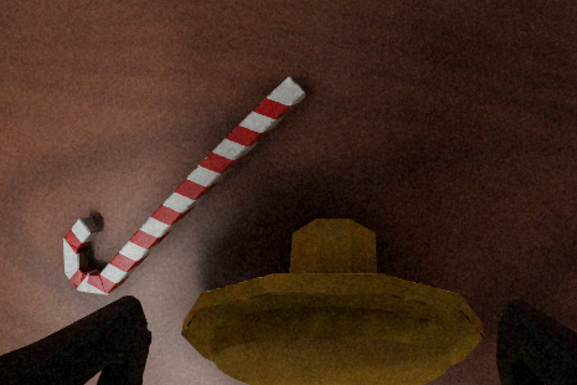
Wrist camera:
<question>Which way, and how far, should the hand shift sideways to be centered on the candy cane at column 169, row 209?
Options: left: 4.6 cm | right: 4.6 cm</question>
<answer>left: 4.6 cm</answer>
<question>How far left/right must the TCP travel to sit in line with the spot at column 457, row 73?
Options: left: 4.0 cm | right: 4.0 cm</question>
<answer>right: 4.0 cm</answer>
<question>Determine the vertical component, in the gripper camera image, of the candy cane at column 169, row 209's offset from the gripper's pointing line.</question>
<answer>up: 1.3 cm</answer>
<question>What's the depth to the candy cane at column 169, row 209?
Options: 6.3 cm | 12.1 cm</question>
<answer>12.1 cm</answer>
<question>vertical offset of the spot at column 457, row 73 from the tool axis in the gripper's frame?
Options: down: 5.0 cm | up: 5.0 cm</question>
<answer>up: 5.0 cm</answer>
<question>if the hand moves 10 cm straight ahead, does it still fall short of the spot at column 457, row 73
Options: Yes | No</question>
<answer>No</answer>
